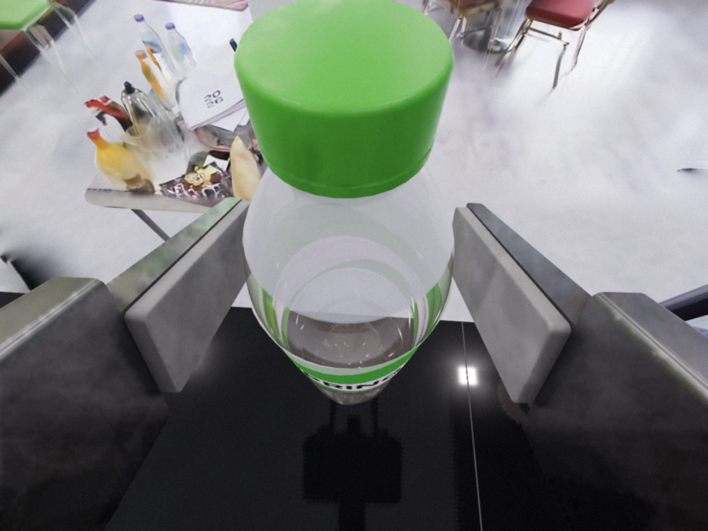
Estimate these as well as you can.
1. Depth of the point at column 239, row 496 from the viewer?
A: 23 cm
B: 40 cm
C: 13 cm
A
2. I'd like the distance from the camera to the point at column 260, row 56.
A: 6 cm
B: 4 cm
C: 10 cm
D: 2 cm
B
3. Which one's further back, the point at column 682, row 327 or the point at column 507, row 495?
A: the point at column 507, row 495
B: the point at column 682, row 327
A
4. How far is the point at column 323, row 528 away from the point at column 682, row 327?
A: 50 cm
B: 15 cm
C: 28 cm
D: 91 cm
C
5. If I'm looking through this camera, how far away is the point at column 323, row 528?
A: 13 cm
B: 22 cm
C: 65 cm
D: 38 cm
B
